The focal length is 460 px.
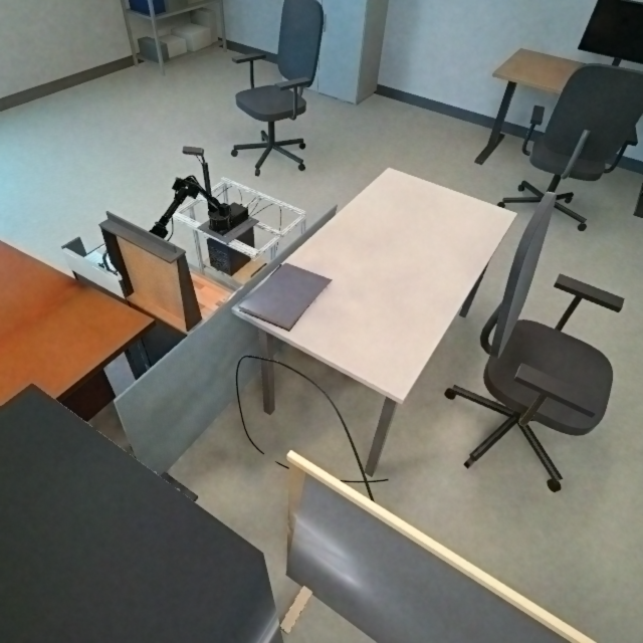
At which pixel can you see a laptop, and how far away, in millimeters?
(300,286), 1769 millimeters

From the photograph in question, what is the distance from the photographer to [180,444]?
1.98 meters

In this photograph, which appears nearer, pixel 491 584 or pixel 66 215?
pixel 491 584

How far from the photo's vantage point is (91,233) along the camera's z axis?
3.04 meters

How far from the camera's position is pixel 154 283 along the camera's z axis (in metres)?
1.79

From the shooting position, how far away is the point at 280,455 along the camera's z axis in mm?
2062

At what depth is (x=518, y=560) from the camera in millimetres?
1822

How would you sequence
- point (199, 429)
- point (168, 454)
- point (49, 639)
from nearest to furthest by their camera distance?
1. point (49, 639)
2. point (168, 454)
3. point (199, 429)

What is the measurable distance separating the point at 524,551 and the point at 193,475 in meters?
1.40

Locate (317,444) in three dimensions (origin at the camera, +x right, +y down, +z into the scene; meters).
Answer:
(-0.016, 0.563, 2.109)

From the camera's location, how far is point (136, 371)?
169.6 centimetres

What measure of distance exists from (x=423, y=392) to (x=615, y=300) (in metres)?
0.93

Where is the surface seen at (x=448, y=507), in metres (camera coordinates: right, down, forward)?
(0.537, 0.787, 1.946)

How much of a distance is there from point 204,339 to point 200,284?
0.40m

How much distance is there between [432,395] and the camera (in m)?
2.33

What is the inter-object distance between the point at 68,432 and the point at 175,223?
2.39 metres

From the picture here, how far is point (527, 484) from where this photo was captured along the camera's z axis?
6.683 ft

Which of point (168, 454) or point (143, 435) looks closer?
point (143, 435)
